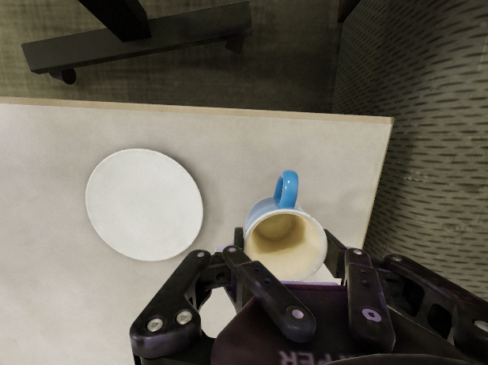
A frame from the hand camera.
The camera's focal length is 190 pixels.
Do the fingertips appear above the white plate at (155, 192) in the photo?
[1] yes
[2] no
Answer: 2
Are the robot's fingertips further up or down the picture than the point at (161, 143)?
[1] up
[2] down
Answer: 2
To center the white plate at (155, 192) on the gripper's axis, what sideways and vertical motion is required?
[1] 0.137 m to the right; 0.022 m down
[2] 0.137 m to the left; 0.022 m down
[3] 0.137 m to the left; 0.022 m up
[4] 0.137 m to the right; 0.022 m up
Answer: 3
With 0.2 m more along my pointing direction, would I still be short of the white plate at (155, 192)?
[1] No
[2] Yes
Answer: 1
